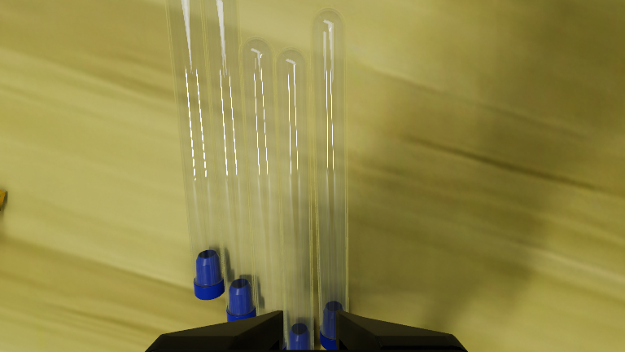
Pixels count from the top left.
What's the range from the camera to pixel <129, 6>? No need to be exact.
approximately 13 cm

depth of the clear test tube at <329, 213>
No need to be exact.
approximately 13 cm

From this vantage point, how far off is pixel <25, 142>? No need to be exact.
approximately 15 cm

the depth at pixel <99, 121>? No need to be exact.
approximately 14 cm

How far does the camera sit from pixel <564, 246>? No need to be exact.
approximately 15 cm

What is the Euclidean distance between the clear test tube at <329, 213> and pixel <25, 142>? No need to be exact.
approximately 16 cm

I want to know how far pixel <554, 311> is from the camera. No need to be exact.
approximately 16 cm

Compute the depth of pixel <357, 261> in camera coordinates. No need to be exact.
approximately 16 cm

